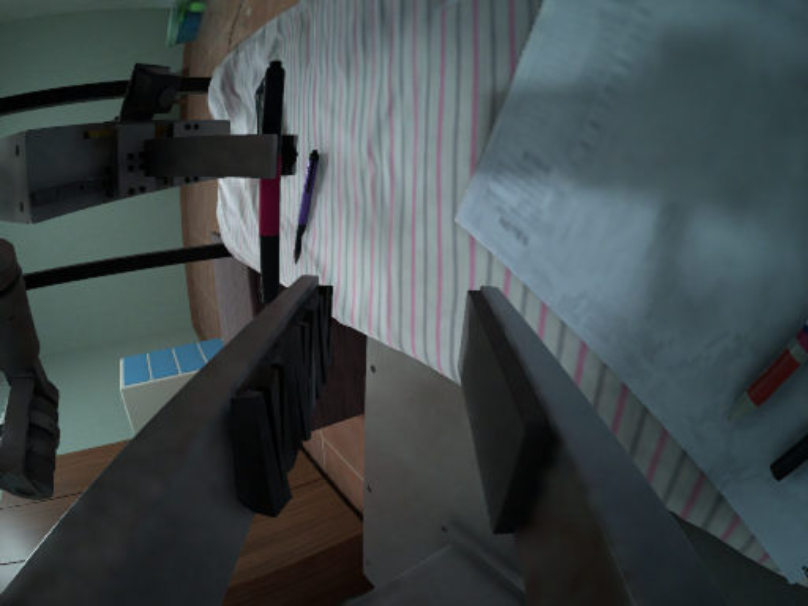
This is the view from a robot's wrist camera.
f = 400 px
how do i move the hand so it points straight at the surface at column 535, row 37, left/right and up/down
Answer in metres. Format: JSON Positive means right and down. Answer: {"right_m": 0.071, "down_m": -0.111}
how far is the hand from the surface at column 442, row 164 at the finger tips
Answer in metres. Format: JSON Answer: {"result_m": 0.206}
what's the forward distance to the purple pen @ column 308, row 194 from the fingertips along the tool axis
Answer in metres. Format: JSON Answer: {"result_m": 0.358}
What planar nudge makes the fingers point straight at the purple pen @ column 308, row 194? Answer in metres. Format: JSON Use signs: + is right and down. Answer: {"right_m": -0.109, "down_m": -0.004}
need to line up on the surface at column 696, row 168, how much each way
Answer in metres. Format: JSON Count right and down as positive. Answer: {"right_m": 0.125, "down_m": -0.043}
